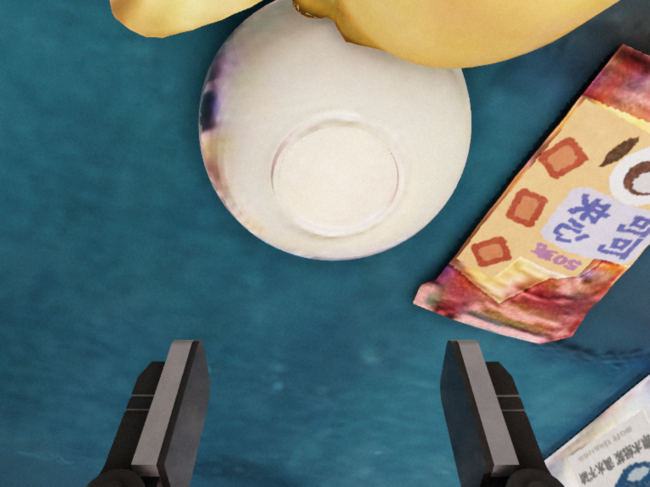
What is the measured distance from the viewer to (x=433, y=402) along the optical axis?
0.37 metres

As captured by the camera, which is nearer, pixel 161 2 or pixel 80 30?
pixel 161 2

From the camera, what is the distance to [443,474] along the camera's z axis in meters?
0.42

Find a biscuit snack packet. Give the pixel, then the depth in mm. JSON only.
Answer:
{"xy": [584, 168], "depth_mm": 246}

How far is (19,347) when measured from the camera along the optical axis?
328 millimetres

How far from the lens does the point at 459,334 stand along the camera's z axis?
32.9 cm

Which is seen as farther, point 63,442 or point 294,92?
point 63,442

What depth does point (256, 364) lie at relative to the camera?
1.120 feet

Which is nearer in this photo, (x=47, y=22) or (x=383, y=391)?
(x=47, y=22)

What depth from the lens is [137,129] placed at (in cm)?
24.8

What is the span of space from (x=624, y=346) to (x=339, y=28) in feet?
0.90

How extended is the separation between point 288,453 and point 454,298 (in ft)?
0.61

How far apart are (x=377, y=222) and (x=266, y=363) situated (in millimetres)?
157

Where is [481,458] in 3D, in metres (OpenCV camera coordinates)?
(0.032, 0.044, 0.110)

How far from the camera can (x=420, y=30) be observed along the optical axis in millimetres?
153

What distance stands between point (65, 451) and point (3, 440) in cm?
4.2

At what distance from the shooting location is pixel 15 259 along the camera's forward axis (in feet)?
0.95

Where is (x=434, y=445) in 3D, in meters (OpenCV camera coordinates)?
(0.080, 0.148, 0.396)
